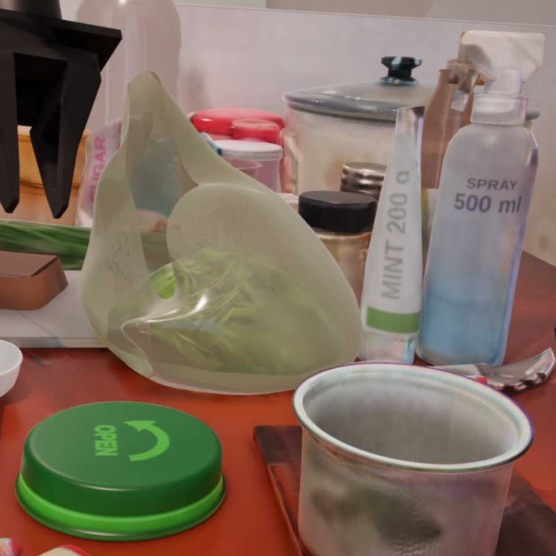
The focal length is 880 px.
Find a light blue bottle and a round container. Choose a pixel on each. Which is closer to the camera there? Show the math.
Light blue bottle: at (457, 294), depth ≈ 63.1 cm
Round container: at (442, 440), depth ≈ 41.1 cm
Comparison: 41.1 < 63.1
Closer to the camera: round container
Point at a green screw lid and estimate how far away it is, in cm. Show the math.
Location: (101, 497)
Edge pixels: (19, 471), (222, 471)
Size in the image = 222 - 19 = 203 px
Real size ≈ 10.0 cm
Distance from the camera = focal length × real size / size in the image = 880 × 10.0 / 203 = 43.3 cm
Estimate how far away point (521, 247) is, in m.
0.63
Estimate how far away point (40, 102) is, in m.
0.51
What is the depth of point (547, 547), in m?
0.41
